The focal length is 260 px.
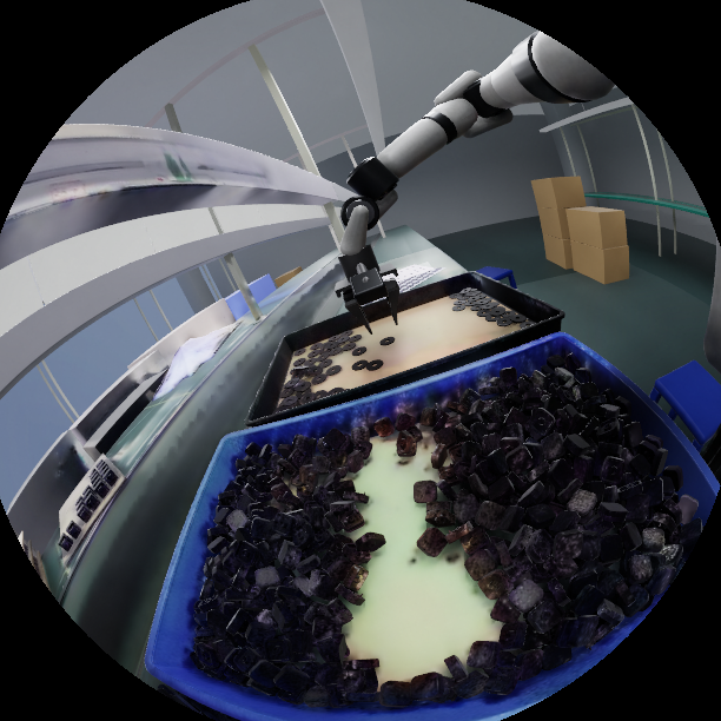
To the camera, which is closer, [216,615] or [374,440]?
[216,615]

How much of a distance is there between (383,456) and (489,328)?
0.280m

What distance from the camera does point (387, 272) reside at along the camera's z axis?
38.5 centimetres

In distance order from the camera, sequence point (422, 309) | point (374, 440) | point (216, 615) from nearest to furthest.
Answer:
point (216, 615), point (374, 440), point (422, 309)

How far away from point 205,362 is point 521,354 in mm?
1083

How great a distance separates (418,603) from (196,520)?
0.222 meters

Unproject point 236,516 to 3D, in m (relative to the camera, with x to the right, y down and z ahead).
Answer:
(-0.118, 0.147, 0.199)

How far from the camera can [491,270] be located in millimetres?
1552

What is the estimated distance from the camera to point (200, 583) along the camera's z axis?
0.154 meters

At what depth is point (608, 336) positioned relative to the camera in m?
1.159

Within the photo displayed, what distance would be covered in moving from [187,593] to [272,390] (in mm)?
346

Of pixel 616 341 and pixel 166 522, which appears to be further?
pixel 616 341

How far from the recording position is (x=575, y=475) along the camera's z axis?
0.142m

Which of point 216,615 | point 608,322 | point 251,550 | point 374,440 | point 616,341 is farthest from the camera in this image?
point 608,322

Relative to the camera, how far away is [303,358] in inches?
21.51

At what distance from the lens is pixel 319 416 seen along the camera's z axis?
0.938ft

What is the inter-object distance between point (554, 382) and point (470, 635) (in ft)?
0.820

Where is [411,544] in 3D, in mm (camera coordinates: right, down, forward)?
(41, 146, 170)

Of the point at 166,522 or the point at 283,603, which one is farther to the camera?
the point at 166,522

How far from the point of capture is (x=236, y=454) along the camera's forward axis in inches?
12.09

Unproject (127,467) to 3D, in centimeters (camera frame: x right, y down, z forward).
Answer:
(-60.6, 27.4, 45.3)

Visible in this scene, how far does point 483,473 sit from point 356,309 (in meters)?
0.306

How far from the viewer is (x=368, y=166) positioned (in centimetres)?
30.7
